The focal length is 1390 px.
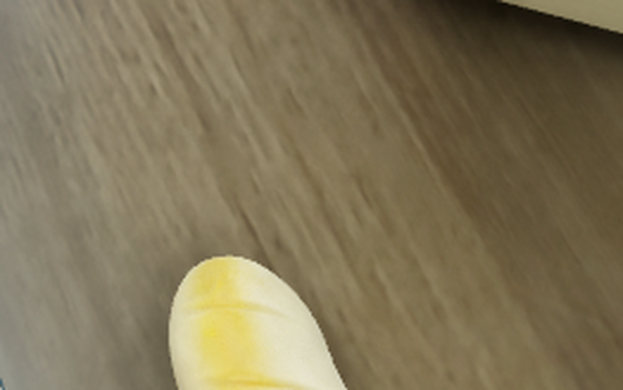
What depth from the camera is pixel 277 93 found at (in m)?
0.325

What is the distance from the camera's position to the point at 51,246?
302 millimetres

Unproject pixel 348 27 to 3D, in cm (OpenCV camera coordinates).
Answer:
(0.9, -4.0, 33.7)

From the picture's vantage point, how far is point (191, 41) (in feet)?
1.096

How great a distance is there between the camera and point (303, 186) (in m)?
0.311

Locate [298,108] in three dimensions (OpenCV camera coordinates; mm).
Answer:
(-3, -20, 323)

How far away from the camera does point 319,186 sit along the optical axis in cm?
31.1

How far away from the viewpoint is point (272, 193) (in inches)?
12.19

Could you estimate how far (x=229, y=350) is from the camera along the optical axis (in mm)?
261

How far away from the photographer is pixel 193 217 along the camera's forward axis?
30.6cm

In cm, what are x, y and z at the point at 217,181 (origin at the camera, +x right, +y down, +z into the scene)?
(-2.1, -0.3, 31.1)

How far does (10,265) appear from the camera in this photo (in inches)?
11.78
